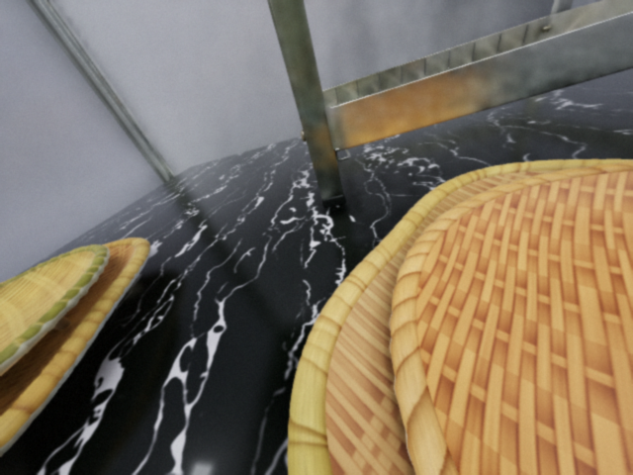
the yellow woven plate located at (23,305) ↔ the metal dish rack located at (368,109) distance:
11.8 inches
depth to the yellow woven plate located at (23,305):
6.3 inches
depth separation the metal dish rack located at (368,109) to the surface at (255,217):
3.2 inches
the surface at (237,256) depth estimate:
6.8 inches
